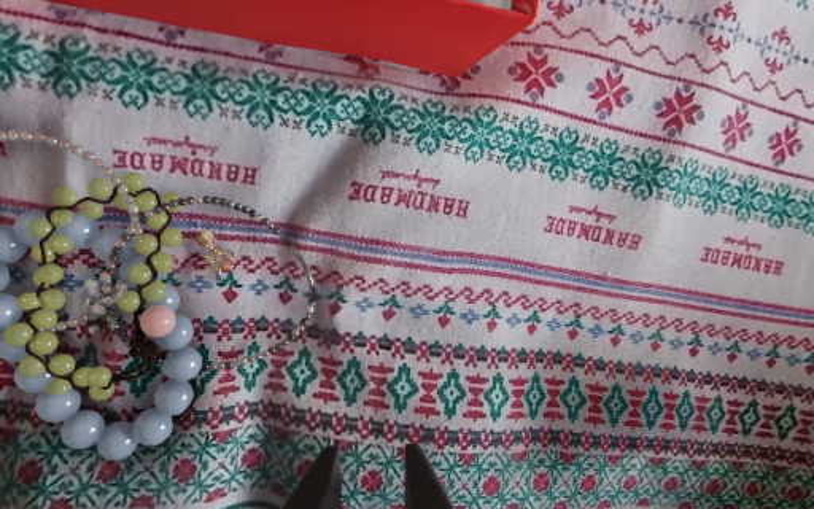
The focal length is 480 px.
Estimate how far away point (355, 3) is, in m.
0.112
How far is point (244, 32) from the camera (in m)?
0.144
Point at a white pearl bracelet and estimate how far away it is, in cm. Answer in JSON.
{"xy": [115, 180], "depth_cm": 14.1}
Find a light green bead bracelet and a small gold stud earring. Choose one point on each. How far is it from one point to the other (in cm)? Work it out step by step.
Light green bead bracelet: at (40, 309), depth ≈ 14.6 cm
Small gold stud earring: at (205, 234), depth ≈ 15.3 cm
Difference across the image ≈ 5.3 cm
Depth difference = 15.3 − 14.6 = 0.7 cm
Straight-line distance = √(difference across the image² + depth difference²) = √(5.3² + 0.7²) = 5.3 cm
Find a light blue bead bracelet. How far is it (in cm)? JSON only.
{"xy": [159, 428], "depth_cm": 15.0}
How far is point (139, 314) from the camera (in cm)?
14.6
